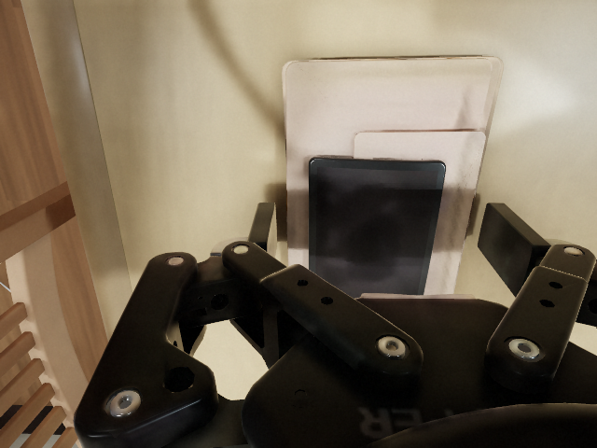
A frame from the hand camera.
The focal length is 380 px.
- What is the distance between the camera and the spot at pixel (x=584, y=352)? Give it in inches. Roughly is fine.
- approximately 3 inches
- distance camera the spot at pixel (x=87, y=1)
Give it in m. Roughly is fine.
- approximately 0.13 metres
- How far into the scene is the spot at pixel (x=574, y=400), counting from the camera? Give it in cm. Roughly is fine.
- approximately 7 centimetres
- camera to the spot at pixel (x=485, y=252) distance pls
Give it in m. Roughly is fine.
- approximately 0.16 metres
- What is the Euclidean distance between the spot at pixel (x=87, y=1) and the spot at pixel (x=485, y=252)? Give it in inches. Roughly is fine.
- approximately 7 inches
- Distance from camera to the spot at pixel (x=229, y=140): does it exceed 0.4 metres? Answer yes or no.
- no
